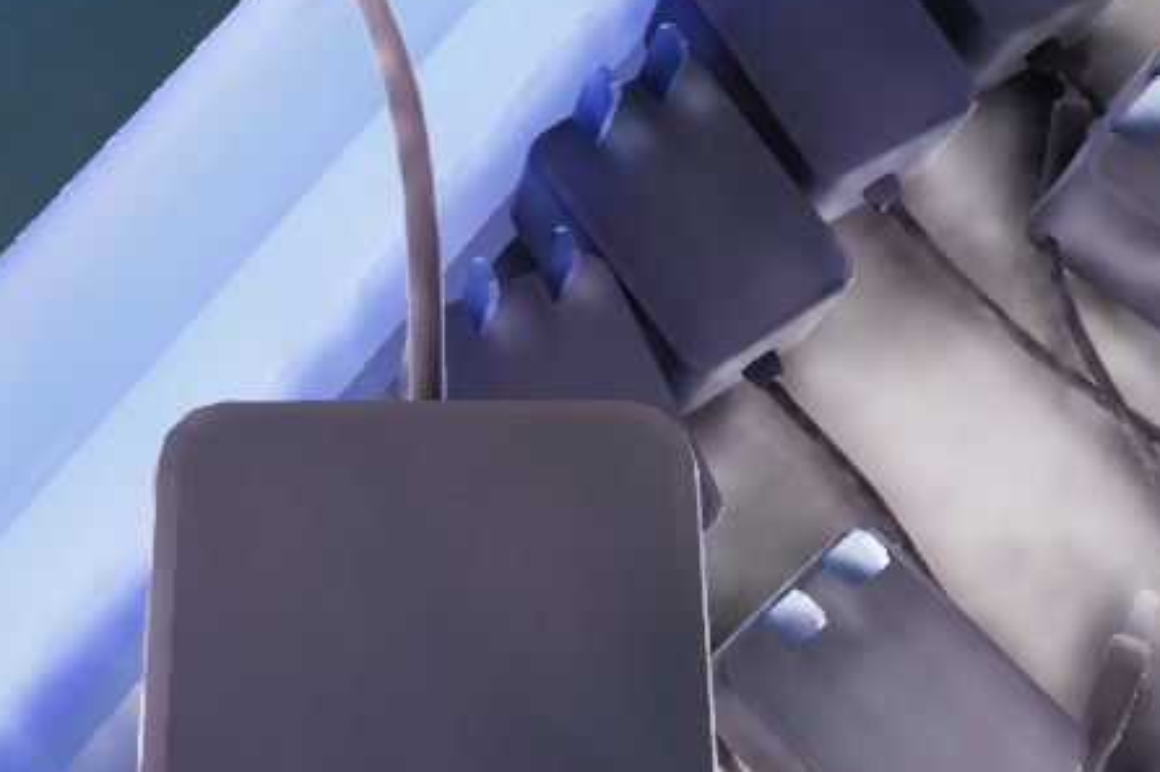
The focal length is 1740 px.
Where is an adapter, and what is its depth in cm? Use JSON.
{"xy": [422, 632], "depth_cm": 10.1}
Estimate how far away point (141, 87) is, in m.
0.30
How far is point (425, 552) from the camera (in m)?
0.10
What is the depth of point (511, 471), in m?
0.10
